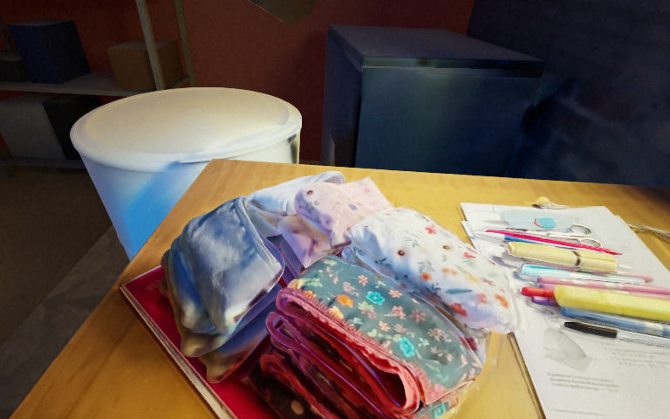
Measured from the camera, the farther of the white floral folded garment located at column 449, row 263 and the dark floral garment located at column 317, row 403 is the white floral folded garment.
The scene depth at the spot at column 23, row 285 is 130.1 cm.
Taking depth into account, the white floral folded garment located at column 449, row 263 and the blue-grey folded garment located at column 182, row 280 are 21.0 cm apart.
